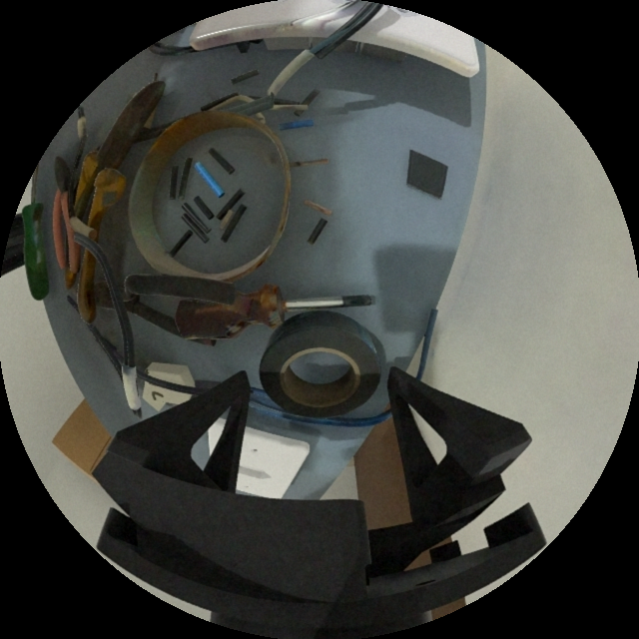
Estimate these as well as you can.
From where the picture was taken, the black insulating tape roll at 276,373 is about 0.110 m away.
Between the black pliers at 179,288 and the blue wires at 323,422, the more distant from the lens is the blue wires.
The estimated depth of the yellow handled wire cutters at 107,196 from the camera is 0.064 m.
Measured from the camera, the closer of the brown handled screwdriver at 220,325 and the spot at 486,406 is the brown handled screwdriver at 220,325.
Measured from the camera, the farther of the spot at 406,446 and the spot at 546,423 is the spot at 546,423.
Seen from the camera, the black cable at 111,280 lies at a depth of 0.054 m.
As far as I can tell, the beige tape roll at 203,120 is 0.059 m from the camera.
